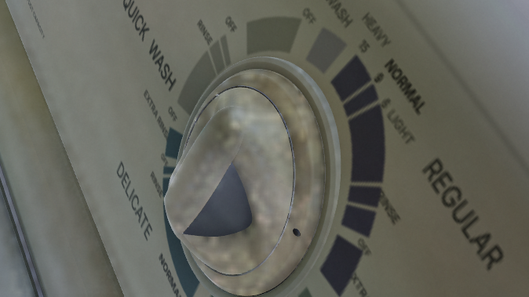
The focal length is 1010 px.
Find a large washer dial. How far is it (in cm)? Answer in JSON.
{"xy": [267, 220], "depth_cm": 26.9}
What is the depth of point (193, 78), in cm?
31.7
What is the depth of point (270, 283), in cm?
27.5
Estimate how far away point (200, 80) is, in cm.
31.4
